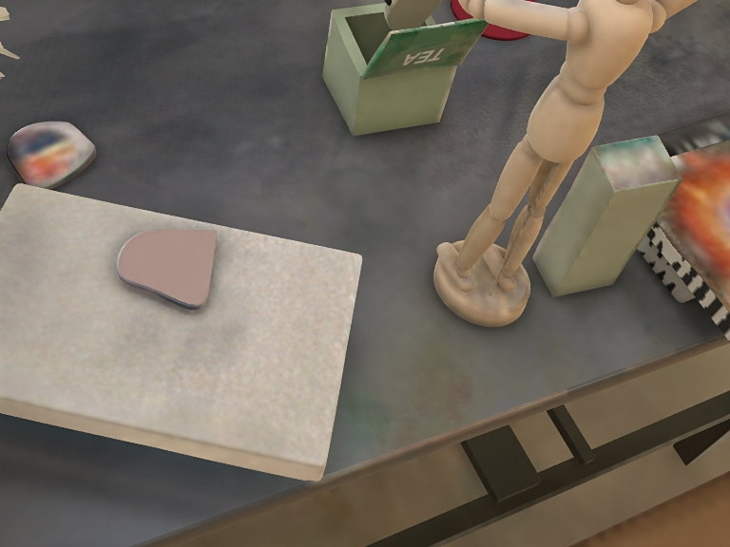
Prompt: which one is more distant the wooden figure mannequin seen at column 481, row 299 or the spot at column 32, row 270
Response: the wooden figure mannequin seen at column 481, row 299

Prompt: 37 cm: is the pink slab seen at column 180, row 282 farther than that from the camera?
Response: yes

Prompt: I'm trying to figure out how much farther back the spot at column 716, row 67 is than the spot at column 312, row 169. Any idea, in centimeters?
Response: 14.6 cm

